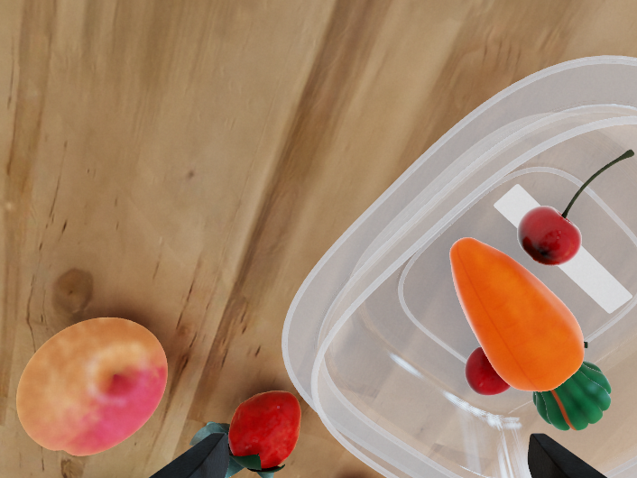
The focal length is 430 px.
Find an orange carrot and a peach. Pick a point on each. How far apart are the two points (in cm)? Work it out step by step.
Orange carrot: at (571, 399), depth: about 17.6 cm
Peach: at (71, 376), depth: about 16.0 cm
Difference in the image plane: about 19.5 cm
Depth difference = 17.6 - 16.0 = 1.6 cm
Total distance = sqrt(difference in the image plane^2 + depth difference^2) = sqrt(19.5^2 + 1.6^2) = 19.6 cm
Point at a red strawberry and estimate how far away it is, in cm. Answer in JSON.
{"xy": [258, 424], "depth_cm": 19.7}
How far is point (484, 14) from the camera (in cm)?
15.3
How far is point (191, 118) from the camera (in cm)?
16.6
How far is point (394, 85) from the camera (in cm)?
16.2
